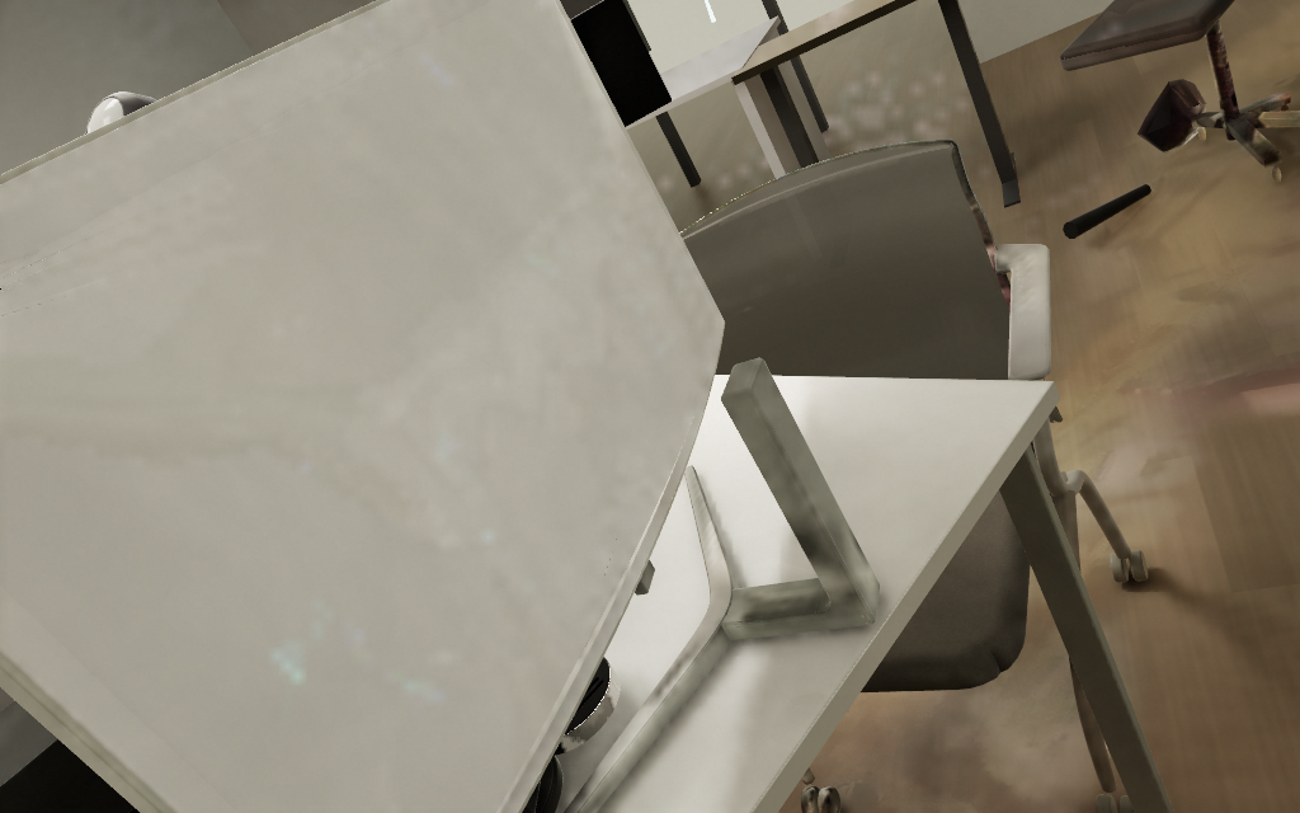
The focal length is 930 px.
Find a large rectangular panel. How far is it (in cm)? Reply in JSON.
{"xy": [232, 422], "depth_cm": 42.5}
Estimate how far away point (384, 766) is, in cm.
47.1
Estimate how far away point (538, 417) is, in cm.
57.9
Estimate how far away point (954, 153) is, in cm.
117.3
